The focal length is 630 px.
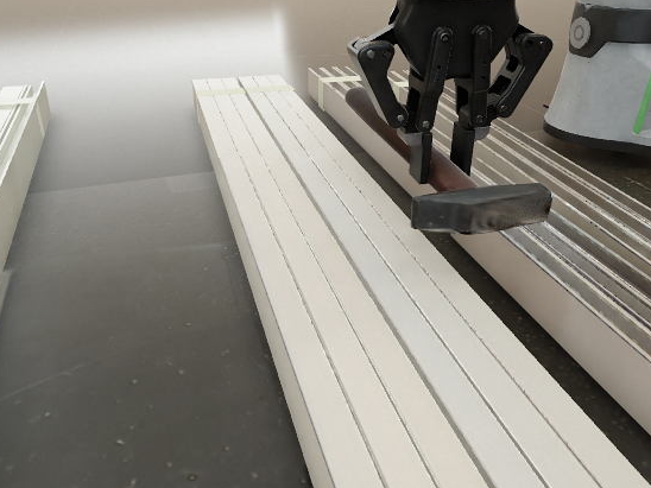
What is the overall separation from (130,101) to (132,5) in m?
1.218

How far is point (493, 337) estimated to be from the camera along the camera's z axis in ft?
1.196

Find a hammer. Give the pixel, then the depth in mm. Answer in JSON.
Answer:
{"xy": [461, 195], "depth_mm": 398}

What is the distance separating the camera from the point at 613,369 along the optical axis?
1.232ft

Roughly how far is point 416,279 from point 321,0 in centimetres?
193.0

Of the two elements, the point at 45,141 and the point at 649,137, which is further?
the point at 45,141

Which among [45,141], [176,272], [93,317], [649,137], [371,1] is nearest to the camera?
[93,317]

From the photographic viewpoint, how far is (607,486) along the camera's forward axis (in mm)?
269

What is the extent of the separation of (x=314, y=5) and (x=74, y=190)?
156.4 cm

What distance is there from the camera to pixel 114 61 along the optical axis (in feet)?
4.132

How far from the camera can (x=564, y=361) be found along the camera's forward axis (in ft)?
1.358

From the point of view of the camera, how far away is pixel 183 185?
2.229 ft

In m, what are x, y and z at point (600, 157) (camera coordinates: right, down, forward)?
(0.331, -0.104, 0.765)

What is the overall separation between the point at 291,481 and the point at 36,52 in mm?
1280

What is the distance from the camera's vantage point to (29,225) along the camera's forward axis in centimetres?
59.2

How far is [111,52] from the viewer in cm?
133.5

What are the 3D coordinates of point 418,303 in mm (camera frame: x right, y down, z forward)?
(58, 37, 397)

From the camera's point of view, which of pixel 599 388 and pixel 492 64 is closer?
pixel 599 388
